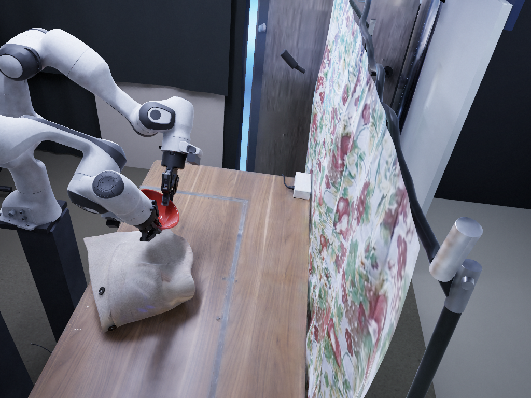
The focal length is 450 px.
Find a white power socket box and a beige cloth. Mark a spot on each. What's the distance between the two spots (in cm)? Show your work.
White power socket box: at (299, 184), depth ≈ 196.1 cm
Beige cloth: at (150, 281), depth ≈ 134.2 cm
Gap across the image ≈ 58.7 cm
Depth gap = 196.1 - 134.2 = 61.9 cm
Straight-line distance = sqrt(gap across the image^2 + depth gap^2) = sqrt(58.7^2 + 61.9^2) = 85.3 cm
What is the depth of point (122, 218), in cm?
112.7
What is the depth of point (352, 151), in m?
0.927
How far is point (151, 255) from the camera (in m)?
1.444
